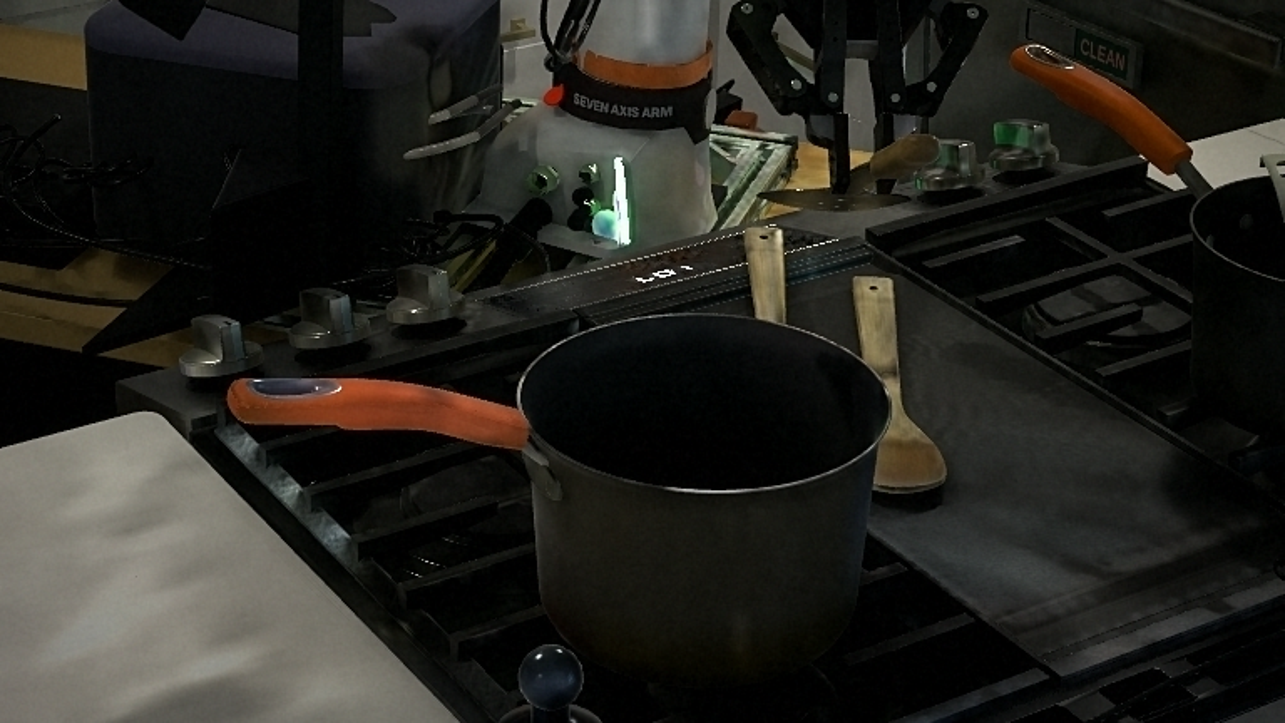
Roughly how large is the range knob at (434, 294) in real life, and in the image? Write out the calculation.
Real span ~ 4.6 cm
Edges: (398, 294), (463, 294)
Span in pixels = 463 - 398 = 65 px
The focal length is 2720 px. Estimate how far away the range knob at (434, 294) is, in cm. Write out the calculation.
Depth = focal length * real span / span in pixels = 2720 * 4.6 / 65 = 192.5 cm
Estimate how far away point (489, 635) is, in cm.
143.7
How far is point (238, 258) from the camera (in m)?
2.10
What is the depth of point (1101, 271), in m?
1.84
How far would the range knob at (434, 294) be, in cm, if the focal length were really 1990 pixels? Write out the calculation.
Depth = focal length * real span / span in pixels = 1990 * 4.6 / 65 = 140.8 cm
